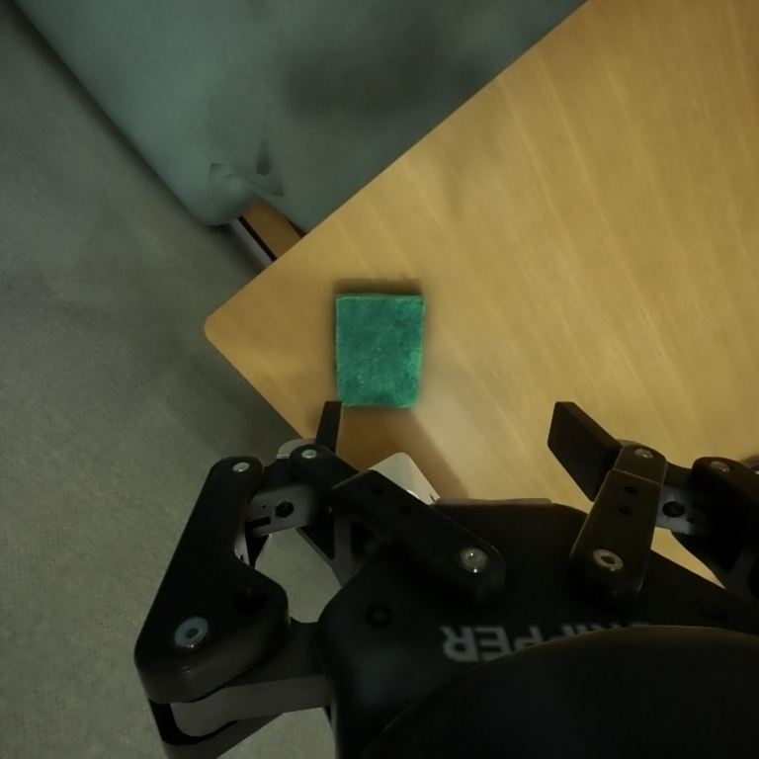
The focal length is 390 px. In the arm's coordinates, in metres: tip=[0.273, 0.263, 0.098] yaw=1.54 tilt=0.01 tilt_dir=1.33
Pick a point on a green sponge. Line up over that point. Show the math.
Green sponge: pixel (381, 324)
Where the gripper would land: (414, 339)
Gap right in the image ≈ -0.022 m
Gap up in the image ≈ 0.010 m
Image right, in the arm's axes = (cos(yaw), sin(yaw)) = (cos(1.54), sin(1.54)) = (0.031, 1.000)
Image up, in the arm's axes = (-sin(yaw), cos(yaw)) = (-1.000, 0.031)
Move = gap right * image right + gap up * image up = -0.022 * (0.031, 1.000) + 0.010 * (-1.000, 0.031) = (-0.011, -0.022) m
New position = tip + move = (0.273, 0.263) + (-0.011, -0.022) = (0.262, 0.241) m
Distance to move = sqrt((-0.011)^2 + (-0.022)^2) = 0.025 m
Already lined up (within 0.02 m)? 0.025 >= 0.02, so no
